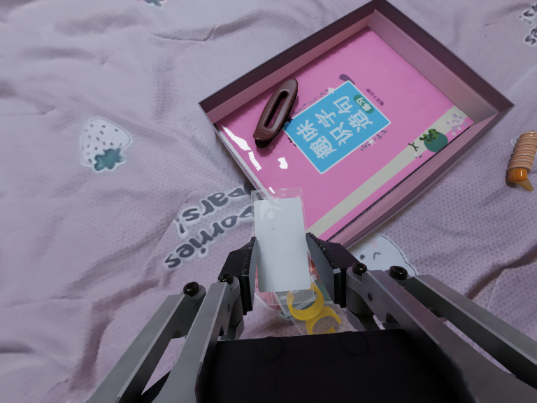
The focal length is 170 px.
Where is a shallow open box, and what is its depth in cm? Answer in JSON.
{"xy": [419, 49], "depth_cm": 24.4}
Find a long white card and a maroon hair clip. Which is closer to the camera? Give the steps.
Long white card: at (273, 257), depth ≈ 12.9 cm
Maroon hair clip: at (286, 92), depth ≈ 23.3 cm
Comparison: 12.9 < 23.3
Closer: long white card
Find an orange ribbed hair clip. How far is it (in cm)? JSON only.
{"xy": [526, 161], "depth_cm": 20.9}
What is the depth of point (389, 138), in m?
0.236
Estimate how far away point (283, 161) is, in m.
0.231
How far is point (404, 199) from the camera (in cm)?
18.7
